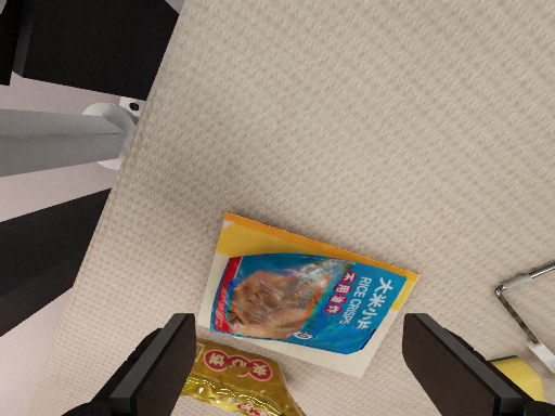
Find the depth of the blue snack bag located at (332, 289). In m, please. 0.219m
How far from the camera would you say the silver wire stand located at (519, 278) is in m? 0.221m
Which of the two, the point at (418, 358) or the point at (42, 56), is further from the camera? the point at (42, 56)
how much farther is the point at (366, 290) compared to the point at (414, 329)
In m, please. 0.141m
The point at (253, 254) and the point at (425, 319): which is further from the camera? the point at (253, 254)
Quick one: depth of the point at (3, 255) in m? 0.397m
Tell me the distance between the silver wire stand located at (519, 278) and the blue snack bag located at (332, 289). In m, please. 0.188m
